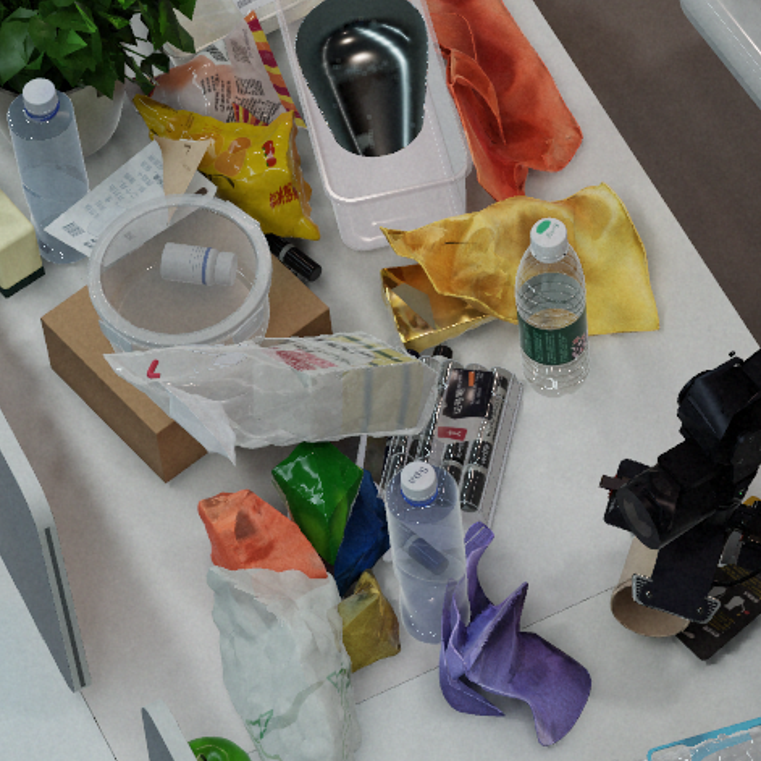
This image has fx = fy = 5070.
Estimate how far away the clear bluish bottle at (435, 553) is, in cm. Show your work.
Actual size ~ 6.2 cm
Endpoints: (392, 559), (465, 550)
Size in the image = sqrt((465 - 392)**2 + (559 - 550)**2) = 74 px
Distance = focal length * actual size / size in the image = 5070 * 6.2 / 74 = 424.8 cm
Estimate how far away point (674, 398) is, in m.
4.565
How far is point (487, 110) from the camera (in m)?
4.727
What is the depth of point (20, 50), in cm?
462.2
